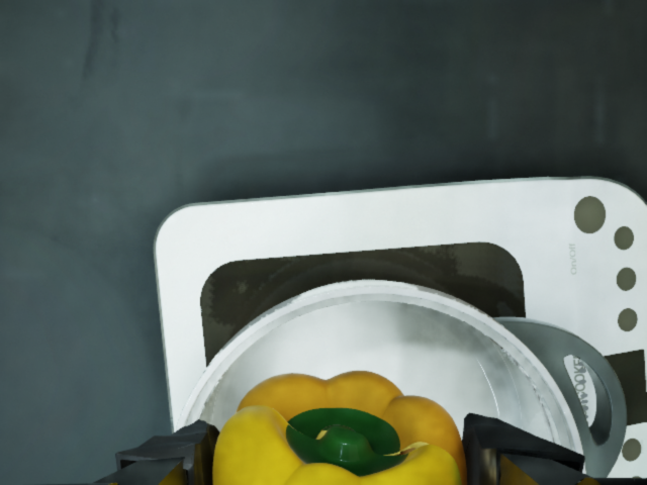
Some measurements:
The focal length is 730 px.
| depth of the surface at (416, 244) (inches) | 10 |
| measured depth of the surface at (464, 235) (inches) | 10 |
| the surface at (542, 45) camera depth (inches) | 11 |
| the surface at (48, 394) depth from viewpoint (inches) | 12 |
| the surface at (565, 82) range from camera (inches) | 11 |
